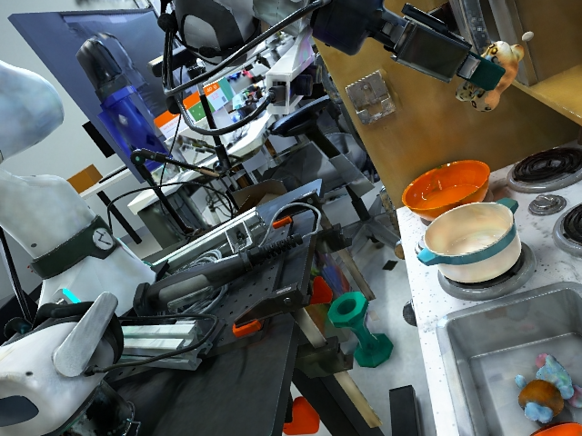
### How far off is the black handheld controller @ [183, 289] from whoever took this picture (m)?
0.596

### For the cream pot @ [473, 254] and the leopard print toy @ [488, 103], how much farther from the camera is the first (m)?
0.163

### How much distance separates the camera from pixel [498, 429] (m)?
0.479

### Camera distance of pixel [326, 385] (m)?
0.686

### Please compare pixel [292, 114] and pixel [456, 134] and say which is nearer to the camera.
pixel [456, 134]

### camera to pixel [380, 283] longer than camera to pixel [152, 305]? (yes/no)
yes

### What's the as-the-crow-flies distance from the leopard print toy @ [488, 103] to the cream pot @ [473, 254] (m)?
0.230

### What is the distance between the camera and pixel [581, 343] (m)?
0.513

